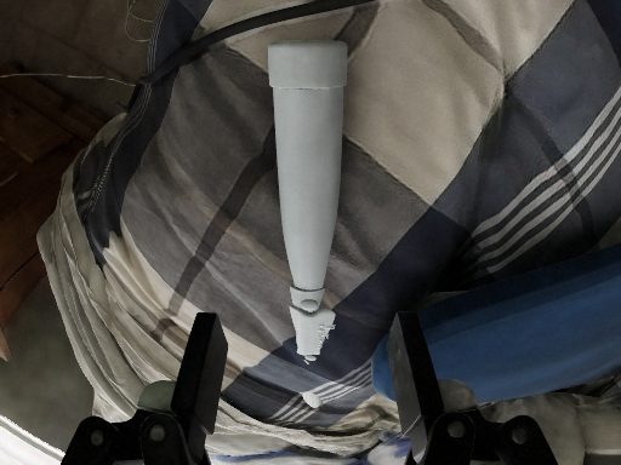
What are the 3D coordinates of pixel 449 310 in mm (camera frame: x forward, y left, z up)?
(145, -73, -41)

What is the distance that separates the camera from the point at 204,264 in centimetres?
17.4

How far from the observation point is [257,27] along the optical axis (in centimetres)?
12.0

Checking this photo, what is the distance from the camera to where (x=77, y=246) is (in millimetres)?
225

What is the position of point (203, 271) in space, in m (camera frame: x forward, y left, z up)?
(0.178, 0.066, -0.024)

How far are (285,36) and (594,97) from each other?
0.167 m

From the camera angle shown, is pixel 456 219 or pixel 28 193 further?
pixel 28 193

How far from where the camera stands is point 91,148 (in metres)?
0.272

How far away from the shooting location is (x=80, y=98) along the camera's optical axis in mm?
681

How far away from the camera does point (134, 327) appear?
230 millimetres

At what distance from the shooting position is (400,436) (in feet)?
1.072

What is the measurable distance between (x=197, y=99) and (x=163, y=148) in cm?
4.0

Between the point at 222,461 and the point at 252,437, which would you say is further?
the point at 222,461

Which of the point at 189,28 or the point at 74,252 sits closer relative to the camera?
the point at 189,28

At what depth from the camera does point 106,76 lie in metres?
0.656

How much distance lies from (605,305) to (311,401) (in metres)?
0.265

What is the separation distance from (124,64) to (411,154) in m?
0.881
